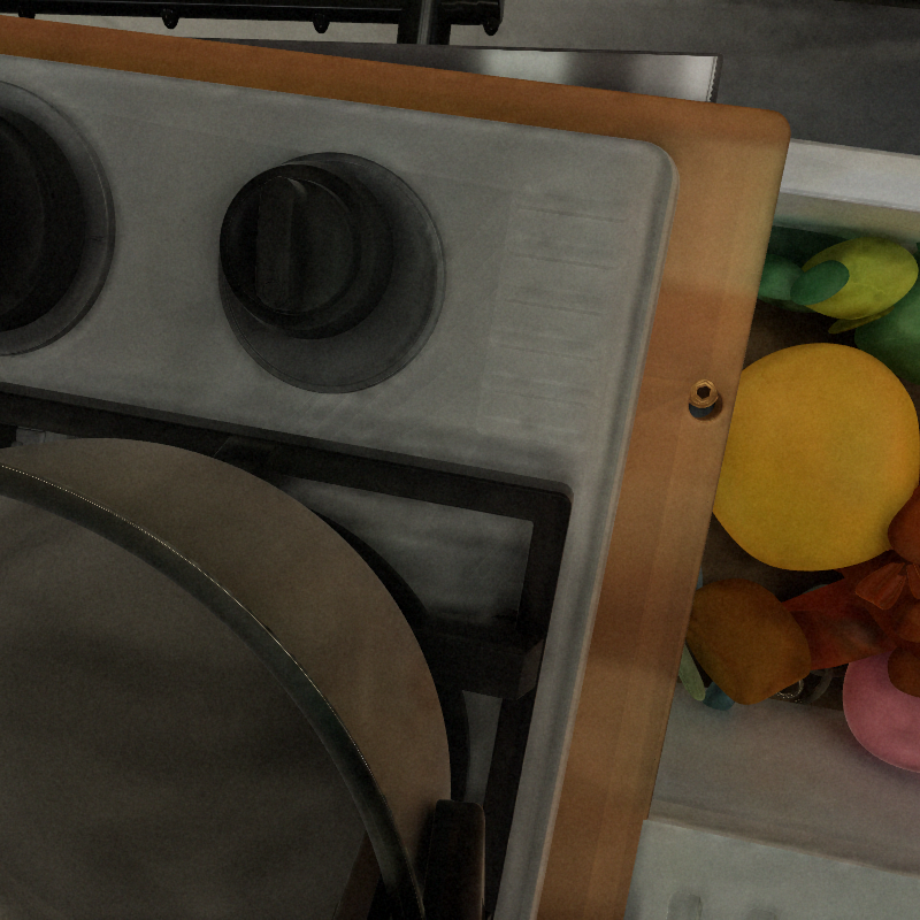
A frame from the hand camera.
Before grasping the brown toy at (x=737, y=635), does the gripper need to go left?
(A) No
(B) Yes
(A) No
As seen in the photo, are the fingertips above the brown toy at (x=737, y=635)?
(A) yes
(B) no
(B) no
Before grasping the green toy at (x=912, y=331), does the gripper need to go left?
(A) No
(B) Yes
(A) No
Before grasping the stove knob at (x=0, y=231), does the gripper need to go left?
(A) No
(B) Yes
(B) Yes
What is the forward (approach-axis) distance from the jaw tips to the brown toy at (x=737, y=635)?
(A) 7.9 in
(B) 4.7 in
(B) 4.7 in
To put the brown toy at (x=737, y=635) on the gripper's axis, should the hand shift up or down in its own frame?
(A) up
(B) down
(B) down
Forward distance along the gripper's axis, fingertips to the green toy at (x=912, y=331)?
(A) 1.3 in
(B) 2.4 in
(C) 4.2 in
(C) 4.2 in
